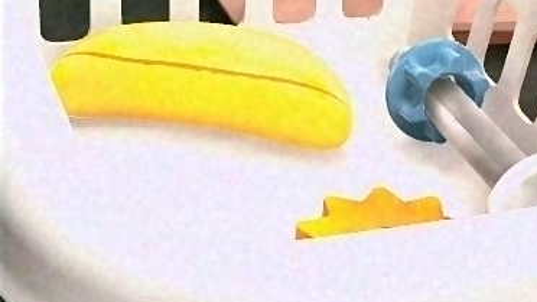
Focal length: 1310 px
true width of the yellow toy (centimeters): 3
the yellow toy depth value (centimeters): 40
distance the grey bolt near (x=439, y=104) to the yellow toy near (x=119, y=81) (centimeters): 10
